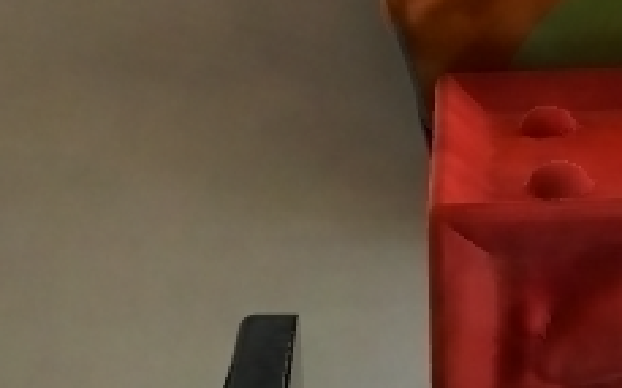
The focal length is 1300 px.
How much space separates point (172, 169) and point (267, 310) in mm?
39

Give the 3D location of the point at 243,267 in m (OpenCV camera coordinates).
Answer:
(-0.015, 0.016, 0.291)

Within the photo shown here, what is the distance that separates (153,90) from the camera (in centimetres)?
27.8

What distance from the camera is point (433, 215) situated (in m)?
0.14

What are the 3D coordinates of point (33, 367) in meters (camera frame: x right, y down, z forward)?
(-0.063, 0.040, 0.304)

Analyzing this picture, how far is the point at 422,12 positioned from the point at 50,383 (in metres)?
0.16

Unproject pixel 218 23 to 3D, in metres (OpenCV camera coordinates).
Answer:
(-0.019, -0.036, 0.272)

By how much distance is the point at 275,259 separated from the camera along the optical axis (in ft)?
0.95

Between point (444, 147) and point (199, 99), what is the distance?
0.13 m

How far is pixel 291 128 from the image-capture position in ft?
0.92

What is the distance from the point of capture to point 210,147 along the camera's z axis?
0.28 meters

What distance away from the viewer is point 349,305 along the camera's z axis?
29.3 cm

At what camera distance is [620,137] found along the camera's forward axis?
170mm

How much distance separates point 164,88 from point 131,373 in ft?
0.23

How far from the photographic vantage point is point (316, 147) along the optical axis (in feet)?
0.92

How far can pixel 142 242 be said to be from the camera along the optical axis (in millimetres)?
291
